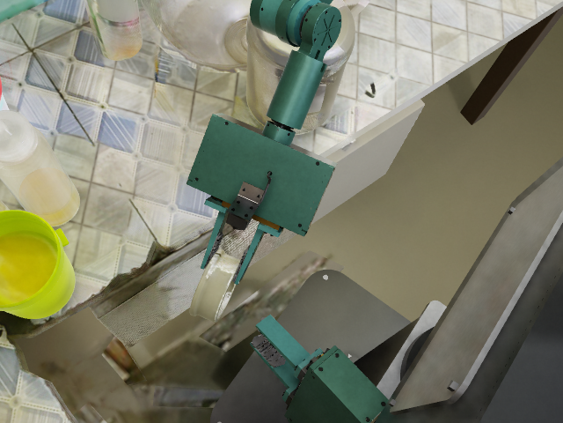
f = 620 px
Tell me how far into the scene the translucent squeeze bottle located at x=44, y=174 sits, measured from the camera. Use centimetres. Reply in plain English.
Somewhere near 78.2 centimeters.
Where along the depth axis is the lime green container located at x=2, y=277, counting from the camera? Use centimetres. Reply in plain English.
80.6 centimeters, roughly.
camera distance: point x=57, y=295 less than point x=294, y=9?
no
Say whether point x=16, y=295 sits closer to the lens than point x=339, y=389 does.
no
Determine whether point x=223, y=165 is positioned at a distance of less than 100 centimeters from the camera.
yes
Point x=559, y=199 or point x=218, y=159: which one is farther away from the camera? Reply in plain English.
It would be point x=218, y=159.
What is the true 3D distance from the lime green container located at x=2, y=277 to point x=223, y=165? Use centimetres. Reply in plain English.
That's roughly 33.9 centimeters.
